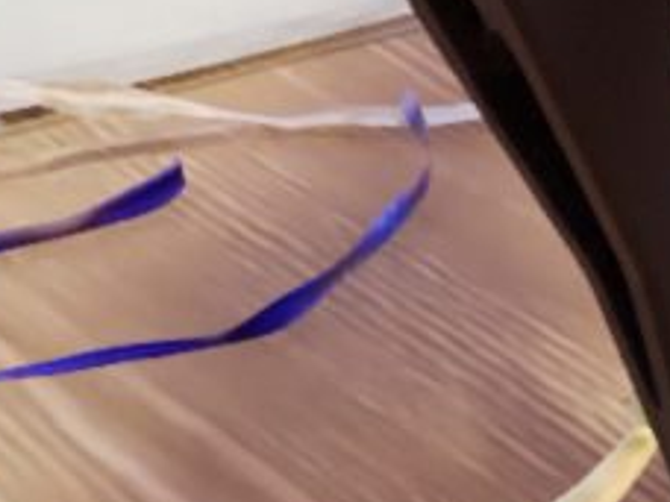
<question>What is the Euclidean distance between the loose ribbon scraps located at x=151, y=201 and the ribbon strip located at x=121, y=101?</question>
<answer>roughly 3.0 cm</answer>
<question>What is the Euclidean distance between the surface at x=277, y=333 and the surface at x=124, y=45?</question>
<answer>roughly 12.1 cm</answer>
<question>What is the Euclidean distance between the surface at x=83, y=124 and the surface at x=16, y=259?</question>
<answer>roughly 5.6 cm</answer>
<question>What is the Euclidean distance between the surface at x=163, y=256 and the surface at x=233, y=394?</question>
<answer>roughly 5.3 cm</answer>
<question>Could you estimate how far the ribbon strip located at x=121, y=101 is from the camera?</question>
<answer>roughly 50.9 cm</answer>
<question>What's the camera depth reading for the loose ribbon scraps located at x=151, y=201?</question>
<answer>roughly 48.7 cm</answer>
